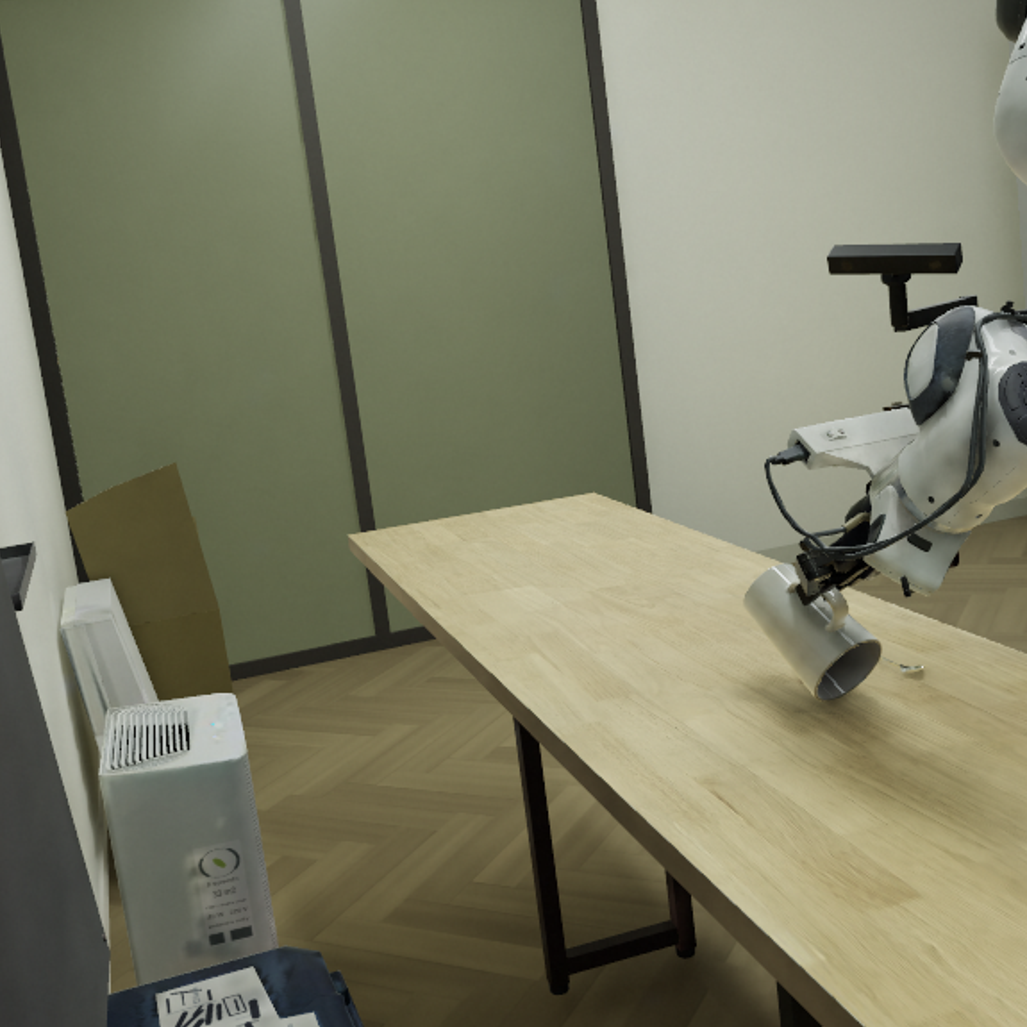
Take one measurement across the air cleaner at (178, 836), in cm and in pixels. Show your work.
Physical span ≈ 21.5 cm
Endpoints: (112, 849), (258, 822)
Span in the image = √((258 − 112)² + (849 − 822)²) = 148 px
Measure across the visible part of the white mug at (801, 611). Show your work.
Physical span ≈ 14.7 cm
Endpoints: (767, 569), (859, 684)
Span in the image = √((859 − 767)² + (684 − 569)²) = 147 px
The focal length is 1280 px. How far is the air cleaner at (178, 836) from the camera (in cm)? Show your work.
Distance from the camera = focal length × physical span ÷ span in the image = 1280 × 21.5 ÷ 148 = 185.9 cm
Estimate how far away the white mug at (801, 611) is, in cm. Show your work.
Distance from the camera = focal length × physical span ÷ span in the image = 1280 × 14.7 ÷ 147 = 128.0 cm
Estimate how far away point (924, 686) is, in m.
1.30
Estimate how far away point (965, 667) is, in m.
1.35
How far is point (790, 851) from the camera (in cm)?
99.2
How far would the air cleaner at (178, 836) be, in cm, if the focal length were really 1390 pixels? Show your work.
Distance from the camera = focal length × physical span ÷ span in the image = 1390 × 21.5 ÷ 148 = 201.9 cm
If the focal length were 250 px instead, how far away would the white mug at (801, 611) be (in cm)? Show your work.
Distance from the camera = focal length × physical span ÷ span in the image = 250 × 14.7 ÷ 147 = 25.0 cm
